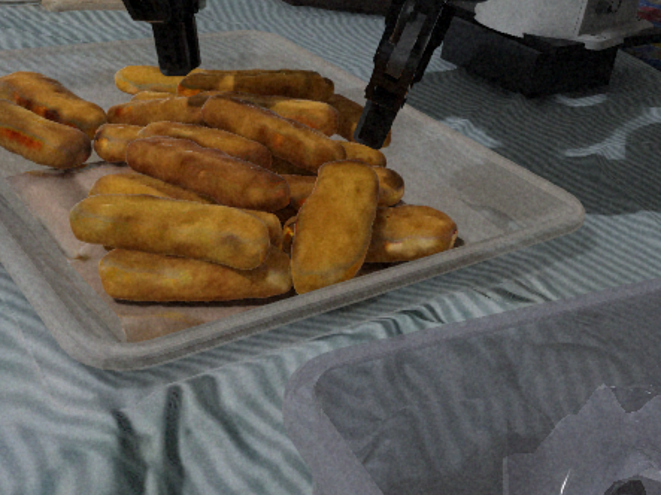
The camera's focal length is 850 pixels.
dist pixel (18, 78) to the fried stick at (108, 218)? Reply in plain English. The segment joining pixel (18, 78) and the fried stick at (108, 218) has a length of 28.4 cm.
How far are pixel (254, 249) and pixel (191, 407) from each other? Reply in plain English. In the real scene, pixel (254, 249) and pixel (191, 407) are separated by 10.0 cm, point to point.
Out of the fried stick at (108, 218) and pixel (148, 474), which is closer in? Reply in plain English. In the comparison between the fried stick at (108, 218) and pixel (148, 474), the closer to the camera is pixel (148, 474).
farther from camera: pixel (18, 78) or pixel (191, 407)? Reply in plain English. Looking at pixel (18, 78) and pixel (191, 407), the one further back is pixel (18, 78).
